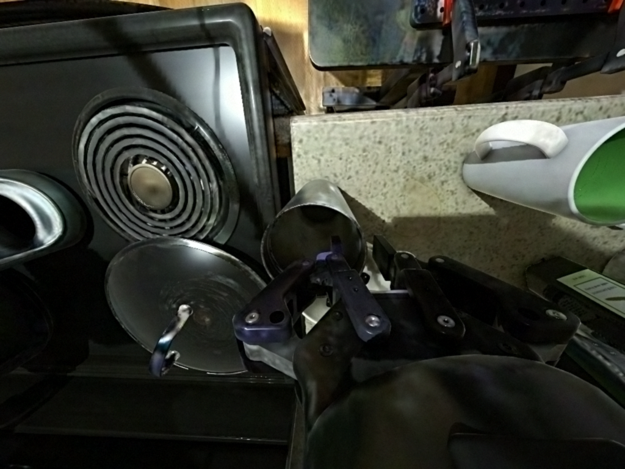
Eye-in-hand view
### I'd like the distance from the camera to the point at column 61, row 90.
Approximately 24.7 centimetres

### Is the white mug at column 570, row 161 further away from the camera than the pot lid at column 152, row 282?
No

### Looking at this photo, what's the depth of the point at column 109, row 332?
Approximately 39.9 centimetres

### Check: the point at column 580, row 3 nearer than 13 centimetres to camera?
No

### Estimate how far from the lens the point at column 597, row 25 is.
Approximately 27.4 centimetres

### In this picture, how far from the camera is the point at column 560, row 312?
Approximately 7.7 centimetres

